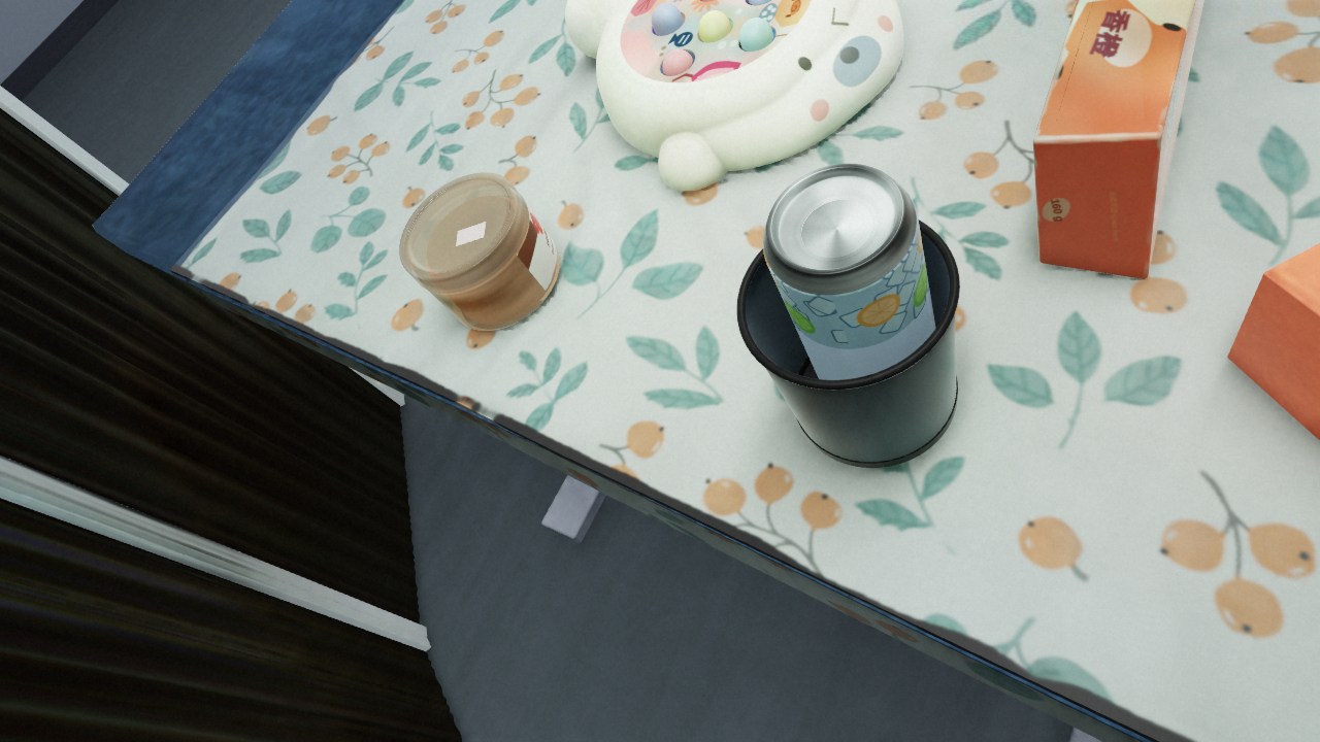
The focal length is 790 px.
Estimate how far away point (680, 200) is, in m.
0.524
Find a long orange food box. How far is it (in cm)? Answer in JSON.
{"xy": [1124, 172], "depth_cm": 34.4}
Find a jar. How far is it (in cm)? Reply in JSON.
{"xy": [536, 272], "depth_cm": 50.1}
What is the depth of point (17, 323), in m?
0.824
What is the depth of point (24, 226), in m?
0.884
